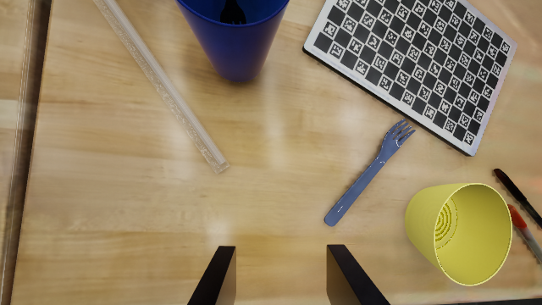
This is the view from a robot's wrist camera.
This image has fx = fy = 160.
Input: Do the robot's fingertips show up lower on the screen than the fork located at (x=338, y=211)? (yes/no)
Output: Yes.
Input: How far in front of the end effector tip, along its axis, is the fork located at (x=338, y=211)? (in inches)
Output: Still 5.3 in.
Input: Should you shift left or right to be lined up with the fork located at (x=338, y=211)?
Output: For the fork located at (x=338, y=211), it's right.
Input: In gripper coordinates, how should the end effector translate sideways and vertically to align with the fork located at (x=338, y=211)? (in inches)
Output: It's 3.2 in right and 1.1 in down in the gripper's frame.
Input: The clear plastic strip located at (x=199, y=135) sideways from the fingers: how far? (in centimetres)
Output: About 8.3 cm left, I think.
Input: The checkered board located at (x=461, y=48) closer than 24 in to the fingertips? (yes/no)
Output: Yes
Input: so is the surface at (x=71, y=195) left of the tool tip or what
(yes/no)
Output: Yes
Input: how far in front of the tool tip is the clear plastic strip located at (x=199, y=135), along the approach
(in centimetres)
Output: Something like 10.6 cm.
